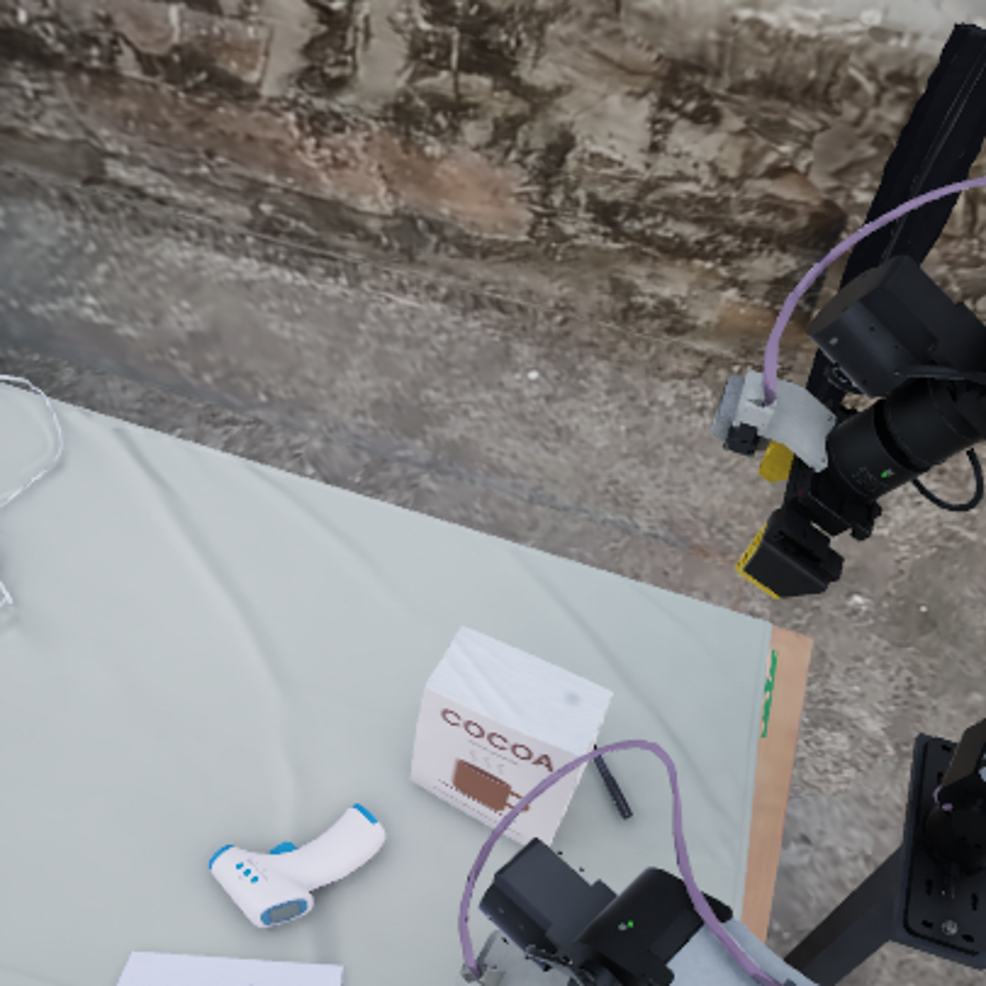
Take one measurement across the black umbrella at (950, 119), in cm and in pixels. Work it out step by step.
True span ~ 9.4 cm
Opposite edges: (915, 102), (985, 137)
Apparent span = sqrt((985 - 915)**2 + (137 - 102)**2) = 78 px
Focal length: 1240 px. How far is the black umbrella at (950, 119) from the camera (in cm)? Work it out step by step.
Distance = focal length * true span / apparent span = 1240 * 9.4 / 78 = 149.4 cm
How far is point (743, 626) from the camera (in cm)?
124.6
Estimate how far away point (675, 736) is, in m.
1.17
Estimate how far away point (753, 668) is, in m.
1.22
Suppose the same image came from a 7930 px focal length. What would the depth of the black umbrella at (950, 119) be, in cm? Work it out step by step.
Distance = focal length * true span / apparent span = 7930 * 9.4 / 78 = 955.7 cm
